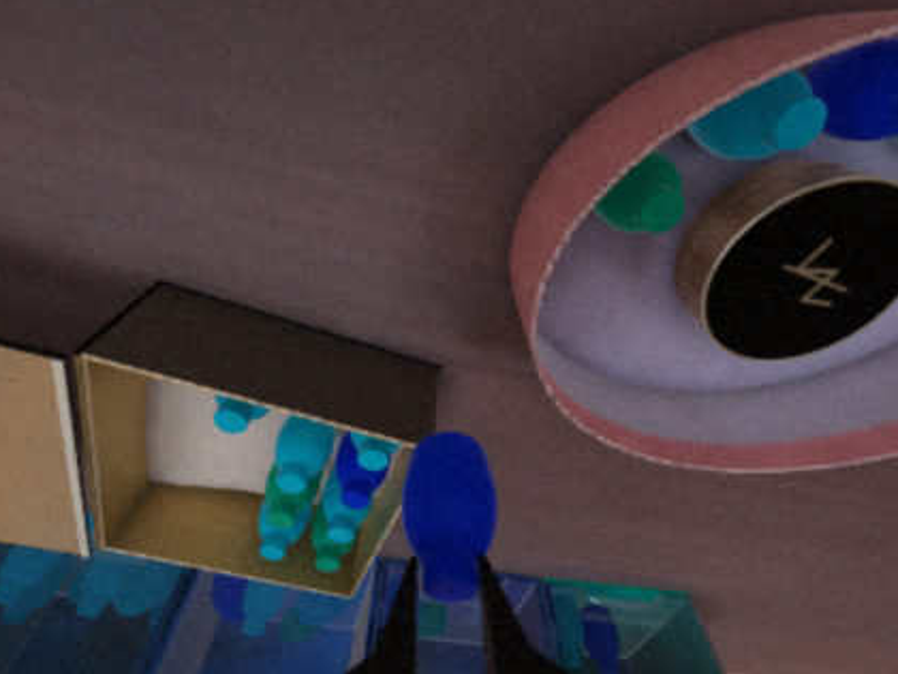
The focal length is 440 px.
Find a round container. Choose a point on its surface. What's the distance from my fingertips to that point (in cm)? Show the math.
Where the fingertips would meet: pixel (450, 558), depth ≈ 11.2 cm
Round container: pixel (813, 240), depth ≈ 14.9 cm
Ahead = object depth - fingertip depth = 14.9 - 11.2 = 3.7 cm
Right of the fingertips ≈ 12.5 cm
Down from the fingertips ≈ -8.9 cm
Distance = √(ahead² + right² + down²) = √(3.7² + 12.5² + (-8.9)²) = 15.8 cm
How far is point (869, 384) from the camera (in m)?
0.199
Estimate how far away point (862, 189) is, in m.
0.140
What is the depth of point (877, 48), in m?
0.124
